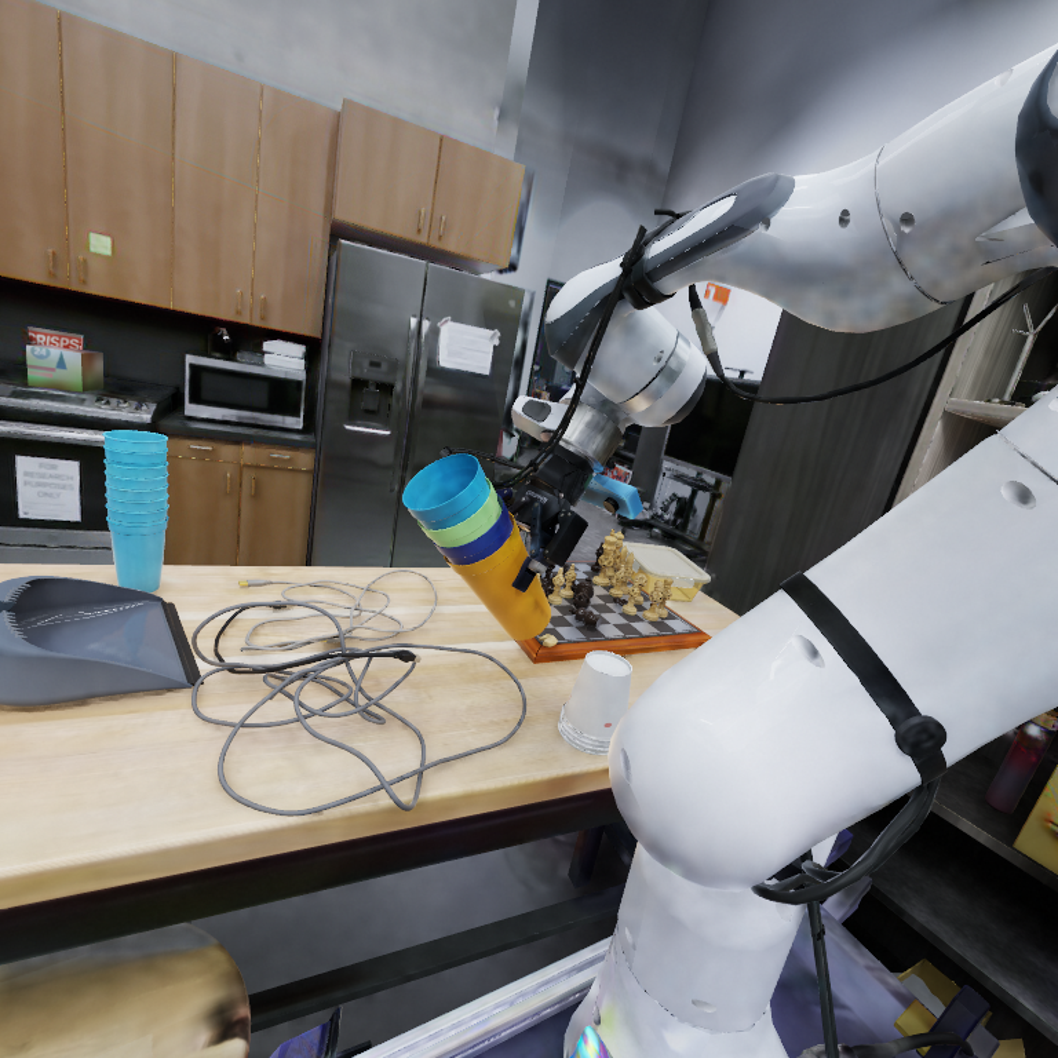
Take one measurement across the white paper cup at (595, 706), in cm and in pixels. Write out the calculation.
Physical span ≈ 10.7 cm
Edges: (582, 735), (619, 656)
Apparent span = √((619 − 582)² + (735 − 656)²) = 87 px
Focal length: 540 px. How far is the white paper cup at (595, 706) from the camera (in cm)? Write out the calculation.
Depth = focal length × physical span ÷ apparent span = 540 × 10.7 ÷ 87 = 66.4 cm
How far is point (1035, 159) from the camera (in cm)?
21.5
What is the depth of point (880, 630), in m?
0.246
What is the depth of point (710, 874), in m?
0.249
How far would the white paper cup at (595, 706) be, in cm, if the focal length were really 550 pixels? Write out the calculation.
Depth = focal length × physical span ÷ apparent span = 550 × 10.7 ÷ 87 = 67.6 cm
